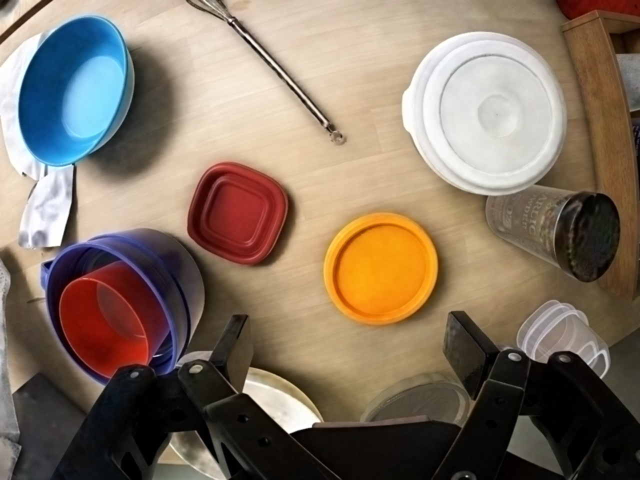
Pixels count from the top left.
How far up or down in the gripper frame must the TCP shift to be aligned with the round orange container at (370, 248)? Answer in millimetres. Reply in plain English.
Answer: Move the gripper 16mm up.
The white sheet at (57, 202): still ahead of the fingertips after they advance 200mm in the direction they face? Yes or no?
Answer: No
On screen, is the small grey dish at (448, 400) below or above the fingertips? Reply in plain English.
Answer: The small grey dish at (448, 400) appears below the fingertips in the picture.
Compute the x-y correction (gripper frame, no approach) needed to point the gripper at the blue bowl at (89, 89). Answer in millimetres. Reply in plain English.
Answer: It needs 203mm left and 145mm up.
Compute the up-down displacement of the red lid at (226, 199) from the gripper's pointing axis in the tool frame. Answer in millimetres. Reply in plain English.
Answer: Offset is 47mm up.
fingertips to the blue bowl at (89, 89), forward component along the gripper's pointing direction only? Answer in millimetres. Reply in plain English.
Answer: About 89mm, forward only.
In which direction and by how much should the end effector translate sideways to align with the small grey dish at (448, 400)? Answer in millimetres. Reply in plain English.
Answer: 109mm right, approximately.
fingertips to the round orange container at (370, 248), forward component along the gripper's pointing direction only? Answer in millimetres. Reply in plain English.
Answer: Around 70mm forward.
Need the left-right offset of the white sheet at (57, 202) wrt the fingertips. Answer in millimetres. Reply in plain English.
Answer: 241mm left.
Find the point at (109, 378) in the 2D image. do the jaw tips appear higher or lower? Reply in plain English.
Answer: The jaw tips are higher in the 2D image.
